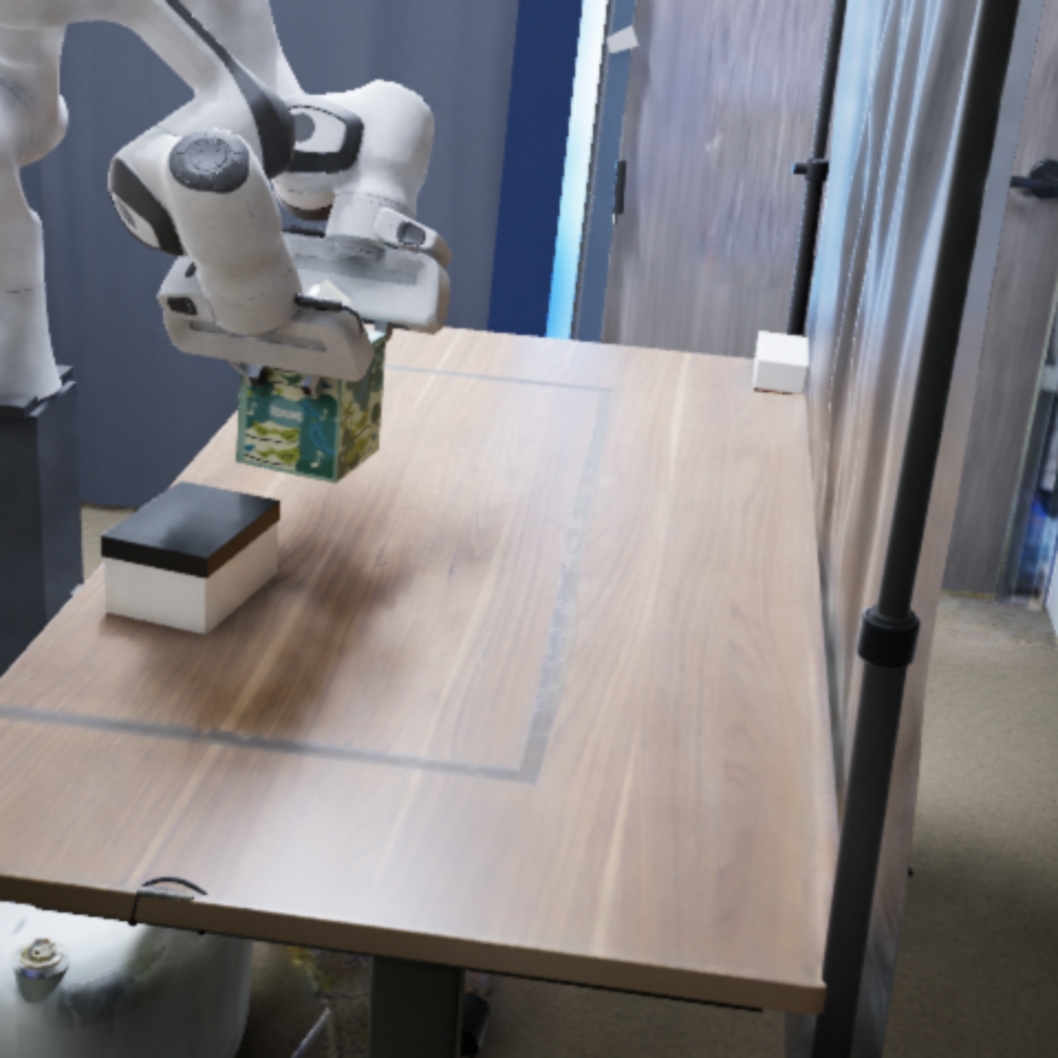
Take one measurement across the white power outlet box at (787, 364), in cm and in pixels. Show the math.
True size: about 7.5 cm
Edges: (754, 361), (808, 367)
Apparent size = sqrt((808 - 754)^2 + (367 - 361)^2) = 54 px
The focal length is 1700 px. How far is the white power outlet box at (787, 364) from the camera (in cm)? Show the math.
Distance from the camera = focal length * true size / apparent size = 1700 * 7.5 / 54 = 236.1 cm
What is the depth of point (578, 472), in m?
2.06
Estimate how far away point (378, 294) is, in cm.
175.9
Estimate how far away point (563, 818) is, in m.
1.36
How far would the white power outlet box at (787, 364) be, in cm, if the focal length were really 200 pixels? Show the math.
Distance from the camera = focal length * true size / apparent size = 200 * 7.5 / 54 = 27.8 cm
